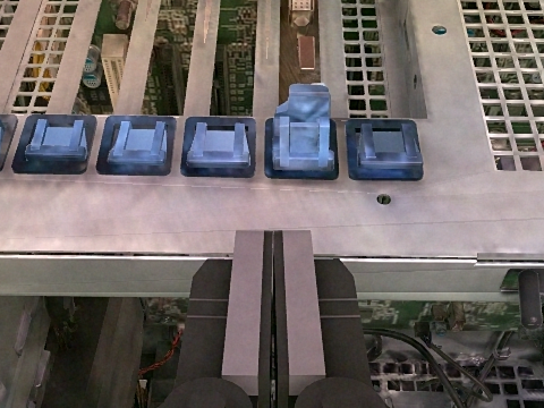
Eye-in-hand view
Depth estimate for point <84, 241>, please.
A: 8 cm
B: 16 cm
B
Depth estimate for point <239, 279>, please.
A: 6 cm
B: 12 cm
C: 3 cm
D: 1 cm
B
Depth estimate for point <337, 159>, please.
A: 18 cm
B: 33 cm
A
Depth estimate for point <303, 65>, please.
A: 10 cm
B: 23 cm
B
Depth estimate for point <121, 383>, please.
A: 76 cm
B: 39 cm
B
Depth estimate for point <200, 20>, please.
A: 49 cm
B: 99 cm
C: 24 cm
C
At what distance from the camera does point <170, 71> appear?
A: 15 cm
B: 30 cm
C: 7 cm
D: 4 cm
B
